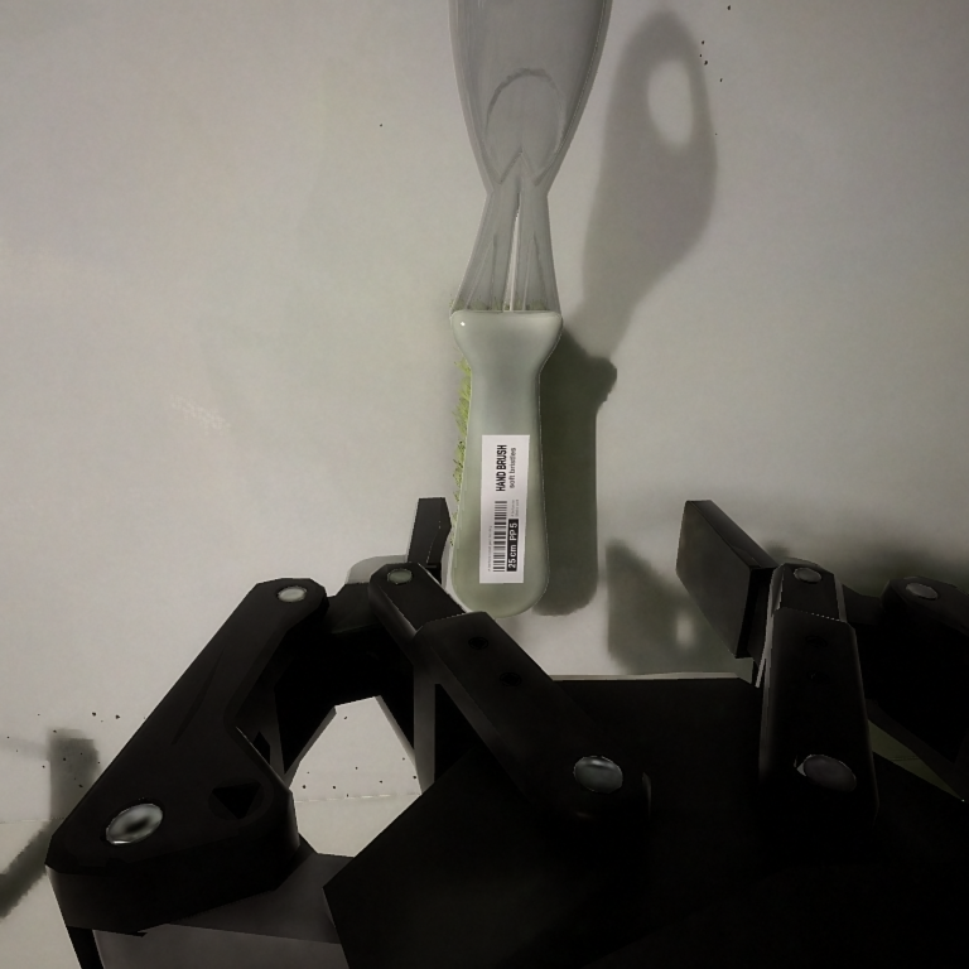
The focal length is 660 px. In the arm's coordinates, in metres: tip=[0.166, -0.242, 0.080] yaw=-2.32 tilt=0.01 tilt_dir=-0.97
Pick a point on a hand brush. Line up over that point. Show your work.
Hand brush: pixel (519, 95)
Going straight down, the gripper lands at: (534, 450)
Gap right in the image ≈ -0.013 m
Gap up in the image ≈ 0.102 m
Image right, in the arm's axes = (cos(yaw), sin(yaw)) = (cos(-2.32), sin(-2.32)) = (-0.681, -0.732)
Image up, in the arm's axes = (-sin(yaw), cos(yaw)) = (0.732, -0.681)
Move = gap right × image right + gap up × image up = -0.013 × (-0.681, -0.732) + 0.102 × (0.732, -0.681) = (0.084, -0.060) m
Target = tip + move = (0.166, -0.242) + (0.084, -0.060) = (0.250, -0.302) m
Distance to move = √(0.084² + (-0.060)²) = 0.103 m
Lined up before the move (within 0.02 m)? 0.103 ≥ 0.02, so no
